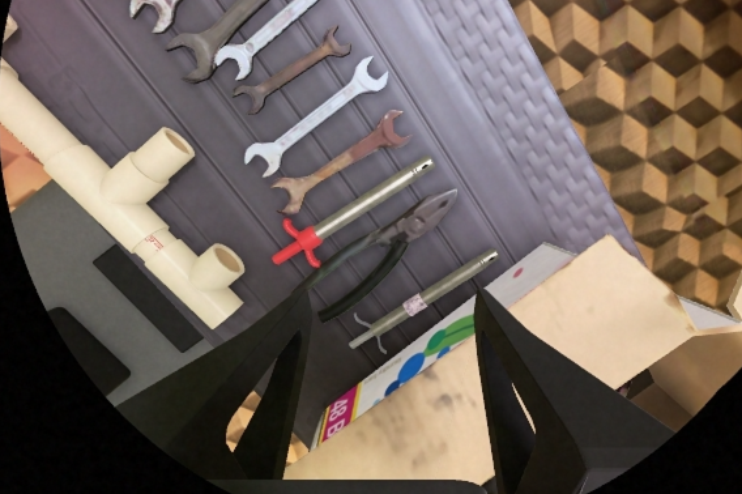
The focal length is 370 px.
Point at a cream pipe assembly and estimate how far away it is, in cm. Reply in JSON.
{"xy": [98, 190], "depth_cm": 31.3}
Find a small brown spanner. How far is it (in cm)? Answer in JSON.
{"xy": [286, 77], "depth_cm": 32.8}
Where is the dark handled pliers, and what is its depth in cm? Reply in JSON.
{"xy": [443, 201], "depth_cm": 35.8}
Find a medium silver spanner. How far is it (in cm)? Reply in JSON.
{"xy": [310, 124], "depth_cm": 33.8}
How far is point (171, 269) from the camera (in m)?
0.33
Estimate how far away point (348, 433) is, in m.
0.23
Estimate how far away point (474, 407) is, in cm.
20.5
